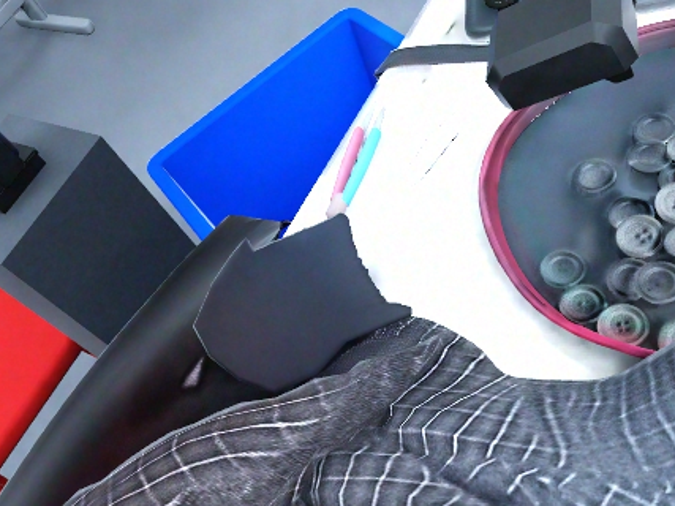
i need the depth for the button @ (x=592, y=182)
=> 16.3 inches.
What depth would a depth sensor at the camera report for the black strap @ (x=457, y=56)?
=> 20.1 inches.
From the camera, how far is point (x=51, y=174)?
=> 23.7 inches.
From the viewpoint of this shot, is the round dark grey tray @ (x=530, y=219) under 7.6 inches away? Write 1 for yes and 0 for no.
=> 0
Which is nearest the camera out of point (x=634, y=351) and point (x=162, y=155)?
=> Point (x=634, y=351).
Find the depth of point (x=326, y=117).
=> 48.5 inches.
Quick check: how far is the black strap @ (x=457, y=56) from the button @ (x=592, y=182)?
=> 6.1 inches.
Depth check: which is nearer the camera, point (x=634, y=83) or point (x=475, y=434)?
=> Point (x=475, y=434).
